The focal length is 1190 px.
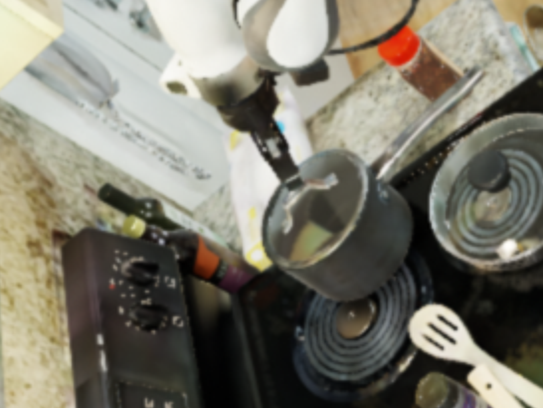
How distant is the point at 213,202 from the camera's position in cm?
201.4

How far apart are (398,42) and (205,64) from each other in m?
0.407

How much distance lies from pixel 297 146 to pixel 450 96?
0.395 metres

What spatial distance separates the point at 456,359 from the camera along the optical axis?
1456mm

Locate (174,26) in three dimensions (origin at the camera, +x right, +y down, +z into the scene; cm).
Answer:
(-10.6, -19.2, 128.6)

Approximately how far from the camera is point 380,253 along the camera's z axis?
60.63 inches

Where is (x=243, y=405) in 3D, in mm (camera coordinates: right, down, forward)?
(-39, 277, 1631)

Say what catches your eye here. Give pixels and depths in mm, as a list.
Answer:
- shiny pot lid (295, 223): 1551 mm
- clear glass lid (494, 211): 1450 mm

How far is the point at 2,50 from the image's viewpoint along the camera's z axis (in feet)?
4.513

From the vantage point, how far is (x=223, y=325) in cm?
171.8

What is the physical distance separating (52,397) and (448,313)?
504 millimetres

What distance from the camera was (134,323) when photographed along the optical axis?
5.027ft

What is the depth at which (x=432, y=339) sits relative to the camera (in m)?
1.494

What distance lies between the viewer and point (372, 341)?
155.3 centimetres
